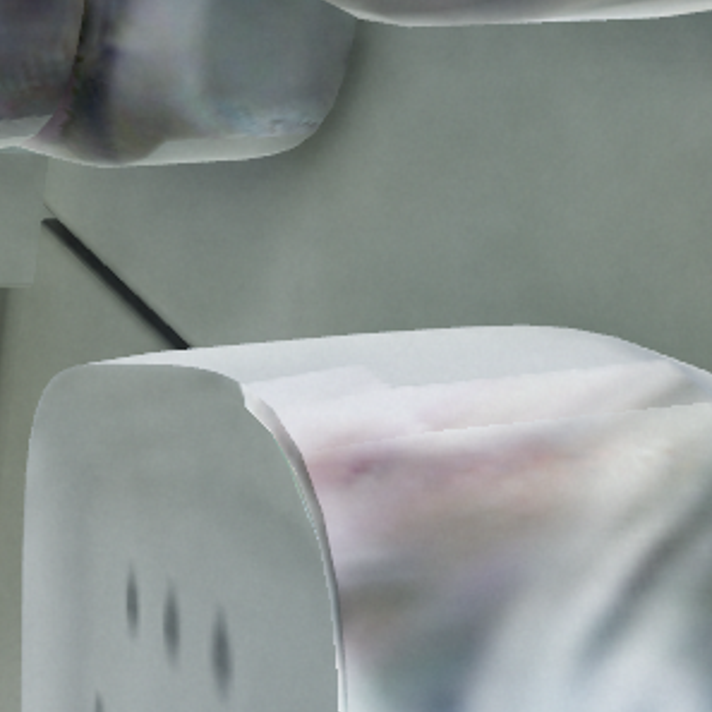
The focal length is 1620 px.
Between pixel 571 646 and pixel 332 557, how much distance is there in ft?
0.052

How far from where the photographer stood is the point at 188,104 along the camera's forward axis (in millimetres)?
213

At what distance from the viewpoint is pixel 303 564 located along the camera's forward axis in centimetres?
11.9

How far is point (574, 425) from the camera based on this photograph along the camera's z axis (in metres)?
0.107

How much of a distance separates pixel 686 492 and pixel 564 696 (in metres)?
0.016

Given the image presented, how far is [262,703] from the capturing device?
0.424 feet

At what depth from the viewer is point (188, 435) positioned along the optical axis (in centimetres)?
14.3

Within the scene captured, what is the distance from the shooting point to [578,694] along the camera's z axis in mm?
99

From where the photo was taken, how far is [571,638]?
0.099 m

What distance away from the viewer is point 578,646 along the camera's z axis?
0.099m

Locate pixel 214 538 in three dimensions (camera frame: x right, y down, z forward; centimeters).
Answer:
(-1.2, 1.6, 14.2)

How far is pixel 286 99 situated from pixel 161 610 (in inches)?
3.42

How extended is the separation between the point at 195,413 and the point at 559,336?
0.105 feet

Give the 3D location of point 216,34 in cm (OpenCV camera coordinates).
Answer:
(-1.8, -4.1, 20.9)

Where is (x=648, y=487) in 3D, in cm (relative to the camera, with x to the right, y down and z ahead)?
(1.9, 0.8, 10.4)

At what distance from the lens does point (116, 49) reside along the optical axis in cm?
20.8
